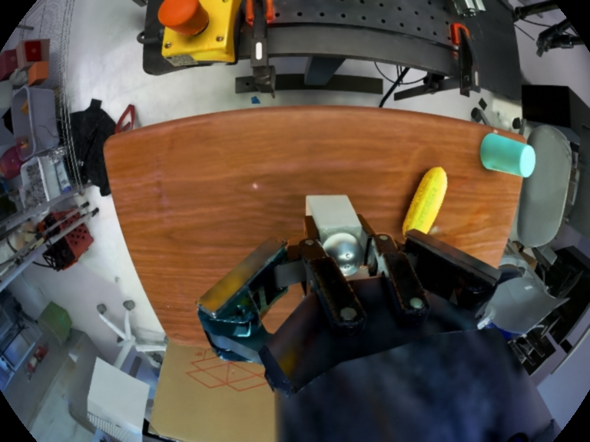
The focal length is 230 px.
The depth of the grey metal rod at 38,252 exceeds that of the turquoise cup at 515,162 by 15.1 inches.
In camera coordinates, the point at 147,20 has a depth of 7.2 inches.
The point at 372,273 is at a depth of 5.2 inches.
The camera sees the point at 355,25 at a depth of 7.9 inches.
